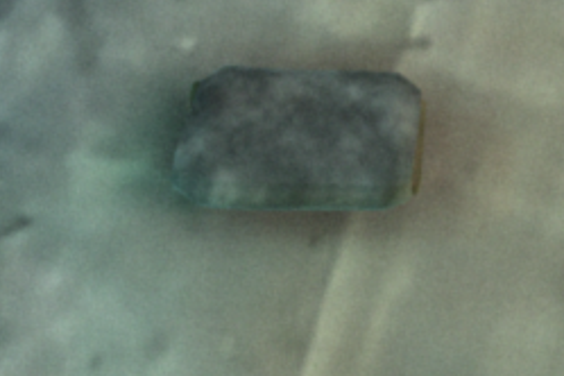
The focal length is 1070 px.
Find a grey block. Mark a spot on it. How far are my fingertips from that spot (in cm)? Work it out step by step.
Where the fingertips would meet: at (271, 258), depth: about 11.4 cm
Grey block: at (325, 155), depth: about 16.4 cm
Forward = object depth - fingertip depth = 16.4 - 11.4 = 5.0 cm
Right of the fingertips: about 0.5 cm
Down from the fingertips: about -1.2 cm
Total distance = sqrt(forward^2 + right^2 + down^2) = sqrt(5.0^2 + 0.5^2 + (-1.2)^2) = 5.2 cm
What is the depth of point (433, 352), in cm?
17.0
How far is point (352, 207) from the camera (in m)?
0.17
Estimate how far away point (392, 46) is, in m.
0.18
